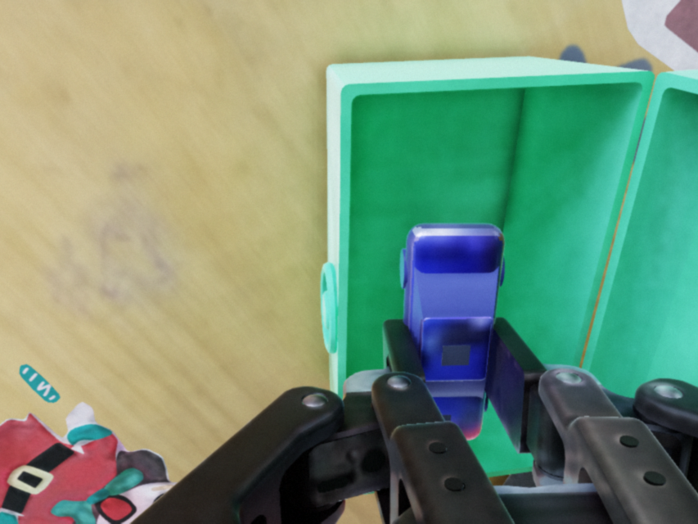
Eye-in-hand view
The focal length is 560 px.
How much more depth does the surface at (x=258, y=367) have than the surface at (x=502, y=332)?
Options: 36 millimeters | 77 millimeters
77 millimeters
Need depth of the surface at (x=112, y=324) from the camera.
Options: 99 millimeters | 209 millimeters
209 millimeters
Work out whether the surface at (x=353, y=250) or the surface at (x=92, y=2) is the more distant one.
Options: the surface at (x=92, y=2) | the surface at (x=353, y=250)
the surface at (x=353, y=250)
